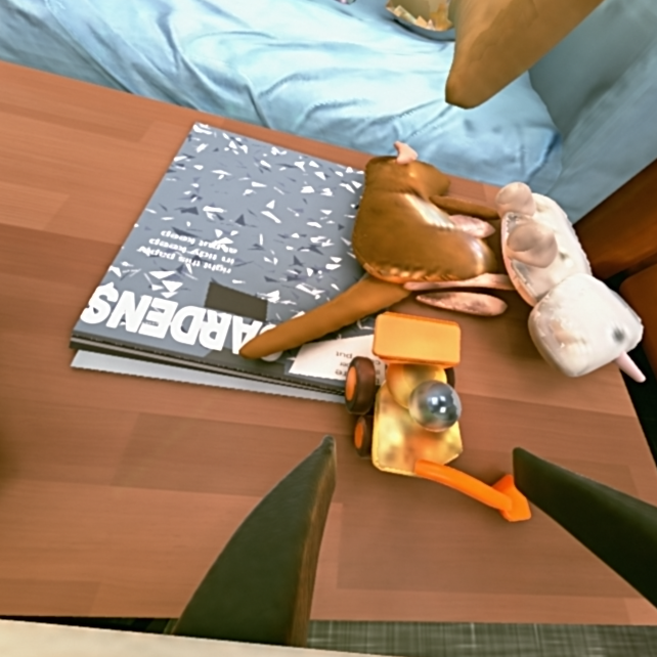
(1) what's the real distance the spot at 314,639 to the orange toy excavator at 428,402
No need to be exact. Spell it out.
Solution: Sixty-five centimetres.
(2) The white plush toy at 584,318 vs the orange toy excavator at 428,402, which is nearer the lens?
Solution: The orange toy excavator.
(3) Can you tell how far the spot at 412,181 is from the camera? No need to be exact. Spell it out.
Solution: Twenty-eight centimetres.
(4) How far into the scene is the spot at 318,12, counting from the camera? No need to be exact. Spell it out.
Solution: Sixty-one centimetres.
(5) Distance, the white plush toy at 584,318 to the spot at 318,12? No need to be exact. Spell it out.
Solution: Eighty-six centimetres.
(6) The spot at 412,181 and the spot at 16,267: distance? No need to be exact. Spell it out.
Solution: Thirty-six centimetres.
